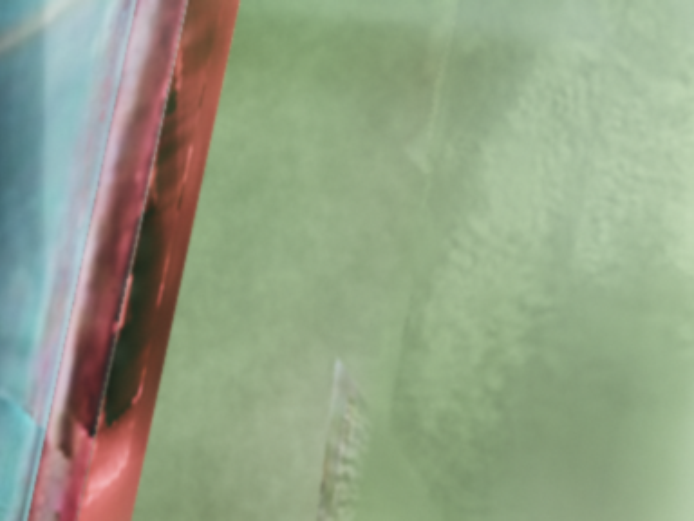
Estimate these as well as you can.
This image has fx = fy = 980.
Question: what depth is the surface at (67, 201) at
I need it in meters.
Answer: about 0.186 meters

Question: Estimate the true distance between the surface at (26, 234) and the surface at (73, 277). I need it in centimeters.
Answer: about 1.4 centimeters

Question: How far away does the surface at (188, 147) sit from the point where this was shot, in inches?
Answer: about 7.6 inches

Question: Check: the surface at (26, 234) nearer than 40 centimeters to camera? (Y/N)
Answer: Y

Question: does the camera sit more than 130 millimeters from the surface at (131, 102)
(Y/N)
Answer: Y

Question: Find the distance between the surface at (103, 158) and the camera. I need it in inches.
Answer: about 7.2 inches

